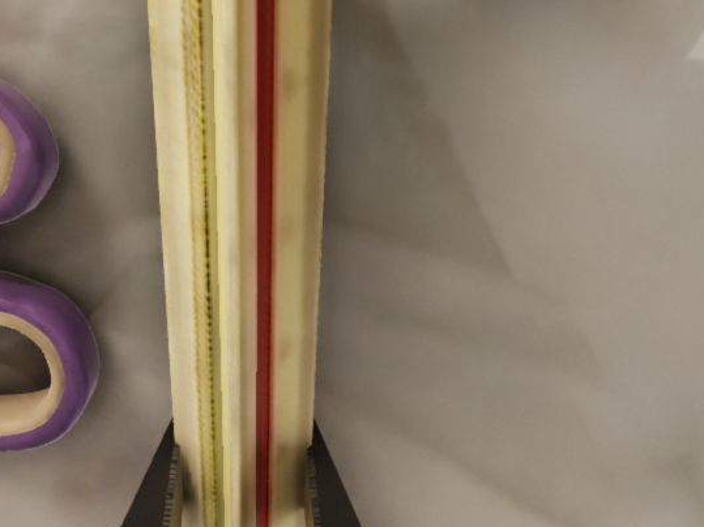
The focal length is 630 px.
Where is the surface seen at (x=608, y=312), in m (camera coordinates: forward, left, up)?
(0.146, -0.054, -0.011)

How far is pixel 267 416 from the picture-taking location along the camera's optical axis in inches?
4.09

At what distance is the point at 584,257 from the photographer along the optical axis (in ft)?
0.465

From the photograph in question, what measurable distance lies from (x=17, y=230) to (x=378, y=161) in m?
0.074

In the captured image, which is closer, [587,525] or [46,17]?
[46,17]

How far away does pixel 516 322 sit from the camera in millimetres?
144

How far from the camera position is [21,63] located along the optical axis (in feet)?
0.376

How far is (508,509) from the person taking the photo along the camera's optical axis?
0.157 m

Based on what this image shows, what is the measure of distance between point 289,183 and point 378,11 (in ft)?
0.152

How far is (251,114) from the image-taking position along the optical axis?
8.1 centimetres

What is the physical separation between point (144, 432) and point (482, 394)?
78 millimetres

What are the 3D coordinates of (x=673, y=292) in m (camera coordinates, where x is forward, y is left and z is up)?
(0.147, -0.067, -0.007)

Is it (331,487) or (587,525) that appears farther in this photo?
(587,525)

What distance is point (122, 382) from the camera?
0.134m

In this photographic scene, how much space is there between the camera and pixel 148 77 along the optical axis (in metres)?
0.119

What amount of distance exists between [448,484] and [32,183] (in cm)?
11.4

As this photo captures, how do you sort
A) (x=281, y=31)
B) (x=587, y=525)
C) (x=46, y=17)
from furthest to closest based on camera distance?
(x=587, y=525) > (x=46, y=17) > (x=281, y=31)
